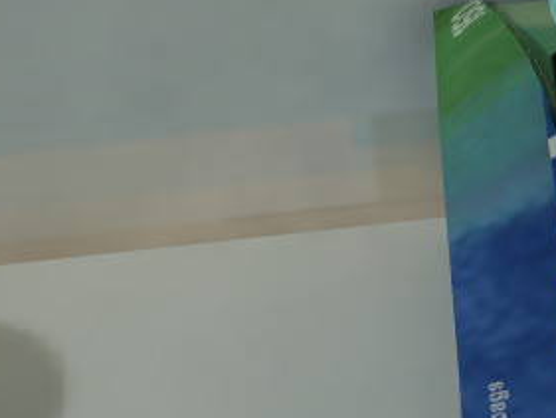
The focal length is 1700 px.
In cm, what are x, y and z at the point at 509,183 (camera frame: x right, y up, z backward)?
(5.4, 0.6, -39.3)

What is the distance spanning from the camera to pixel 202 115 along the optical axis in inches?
19.79

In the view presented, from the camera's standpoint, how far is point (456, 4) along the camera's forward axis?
0.48 m

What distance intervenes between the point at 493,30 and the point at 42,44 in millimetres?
131

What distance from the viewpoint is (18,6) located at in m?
0.48

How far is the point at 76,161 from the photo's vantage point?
20.12 inches

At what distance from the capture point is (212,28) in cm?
48.5

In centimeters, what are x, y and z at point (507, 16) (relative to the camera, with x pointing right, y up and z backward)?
(6.3, 5.3, -46.9)

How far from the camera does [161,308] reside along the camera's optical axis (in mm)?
507

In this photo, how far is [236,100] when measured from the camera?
0.50 metres

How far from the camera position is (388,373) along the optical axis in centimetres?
47.3

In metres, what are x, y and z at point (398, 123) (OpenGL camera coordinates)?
(0.036, 0.025, -0.506)

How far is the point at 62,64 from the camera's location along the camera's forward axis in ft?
1.61
